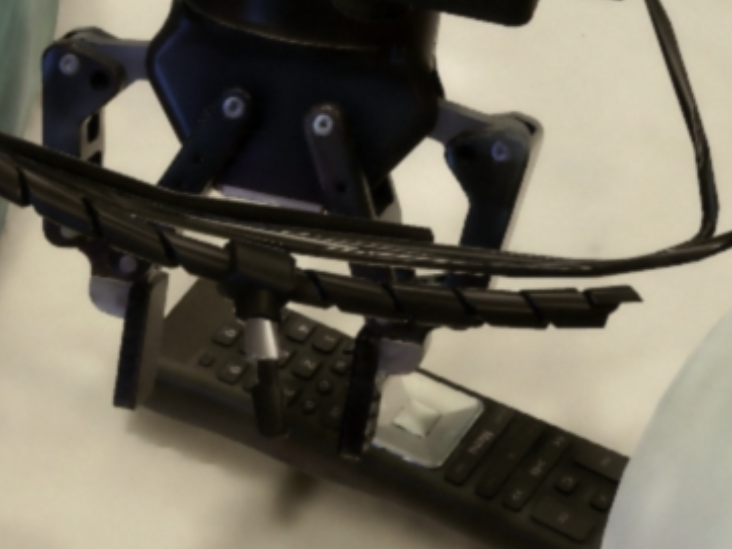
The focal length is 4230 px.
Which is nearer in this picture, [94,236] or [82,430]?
[94,236]

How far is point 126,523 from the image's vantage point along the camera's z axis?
4.408 ft

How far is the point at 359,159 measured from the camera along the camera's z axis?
3.863 ft

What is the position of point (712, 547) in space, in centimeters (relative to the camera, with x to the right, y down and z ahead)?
(4.0, 3.2, 48.9)

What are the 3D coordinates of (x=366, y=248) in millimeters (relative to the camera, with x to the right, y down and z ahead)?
(0, -7, 1074)

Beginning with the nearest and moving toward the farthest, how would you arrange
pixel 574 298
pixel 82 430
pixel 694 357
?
pixel 694 357, pixel 574 298, pixel 82 430

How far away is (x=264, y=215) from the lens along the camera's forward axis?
1.093 m

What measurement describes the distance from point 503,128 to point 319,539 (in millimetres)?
217

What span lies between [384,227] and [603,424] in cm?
29.5

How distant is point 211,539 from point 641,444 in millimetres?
827

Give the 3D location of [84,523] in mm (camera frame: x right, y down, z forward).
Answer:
(-89, 79, 1344)

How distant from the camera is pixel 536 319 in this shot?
101.4cm

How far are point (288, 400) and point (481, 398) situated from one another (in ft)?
0.202

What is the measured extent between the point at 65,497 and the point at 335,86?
0.767 ft

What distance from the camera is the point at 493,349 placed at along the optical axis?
1.401 m

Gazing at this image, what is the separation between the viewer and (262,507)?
4.421ft

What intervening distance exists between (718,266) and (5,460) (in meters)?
0.252

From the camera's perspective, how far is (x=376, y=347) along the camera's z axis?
1.190 metres

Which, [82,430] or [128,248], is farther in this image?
[82,430]

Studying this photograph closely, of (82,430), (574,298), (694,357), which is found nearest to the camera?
(694,357)

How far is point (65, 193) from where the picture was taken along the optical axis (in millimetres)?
1019

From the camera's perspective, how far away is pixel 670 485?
1.642 feet

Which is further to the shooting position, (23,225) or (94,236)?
(23,225)
